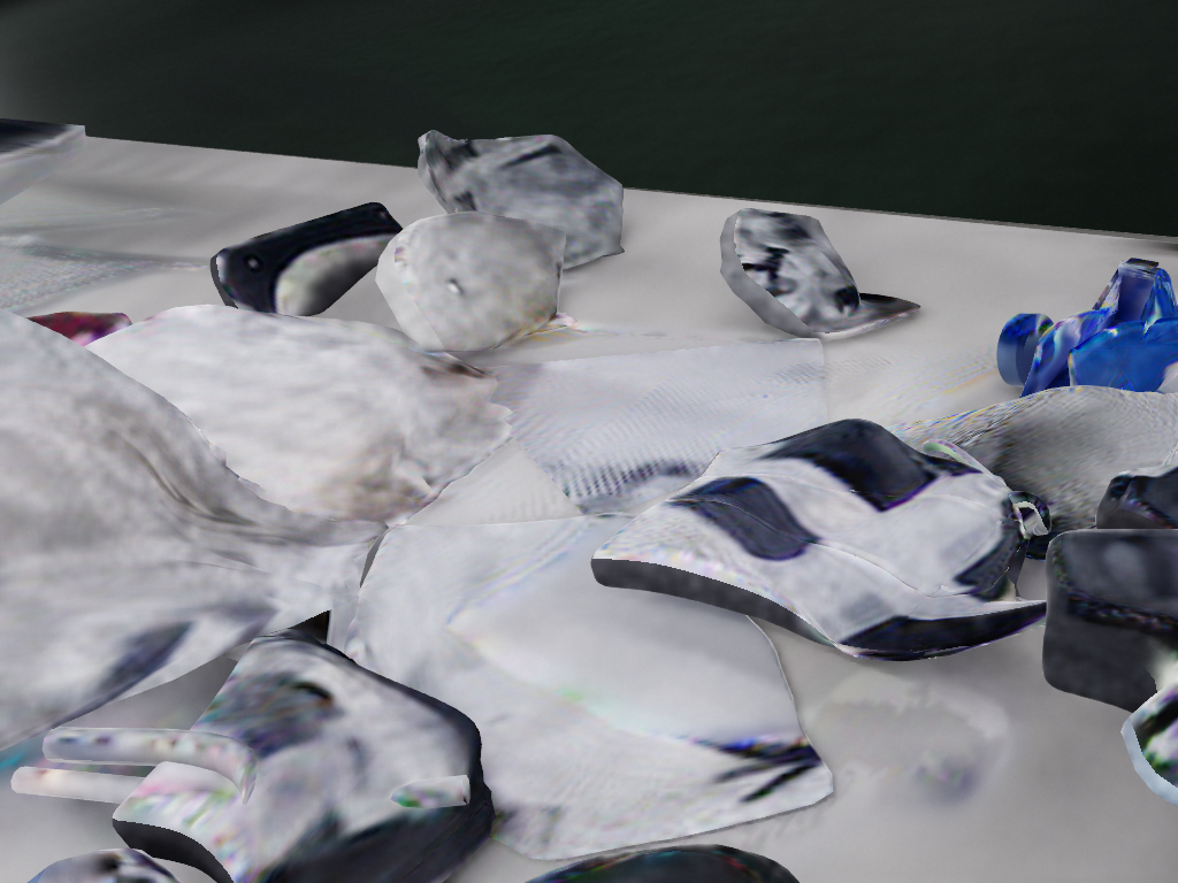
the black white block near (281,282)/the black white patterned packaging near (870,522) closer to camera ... the black white patterned packaging
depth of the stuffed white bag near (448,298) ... 1.4m
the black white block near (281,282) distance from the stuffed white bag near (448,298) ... 0.3m
